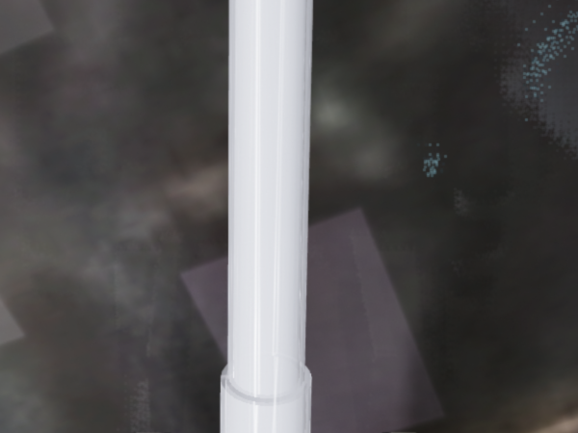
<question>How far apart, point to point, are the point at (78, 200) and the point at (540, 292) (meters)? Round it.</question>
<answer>around 0.06 m</answer>
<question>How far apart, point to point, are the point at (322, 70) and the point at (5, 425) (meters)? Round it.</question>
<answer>around 0.07 m</answer>
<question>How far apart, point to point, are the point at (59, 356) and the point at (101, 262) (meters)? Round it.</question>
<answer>around 0.02 m</answer>
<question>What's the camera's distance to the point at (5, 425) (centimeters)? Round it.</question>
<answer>around 14 cm</answer>
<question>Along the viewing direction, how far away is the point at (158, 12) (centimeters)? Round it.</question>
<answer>around 11 cm</answer>
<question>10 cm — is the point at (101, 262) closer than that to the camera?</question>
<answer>no</answer>
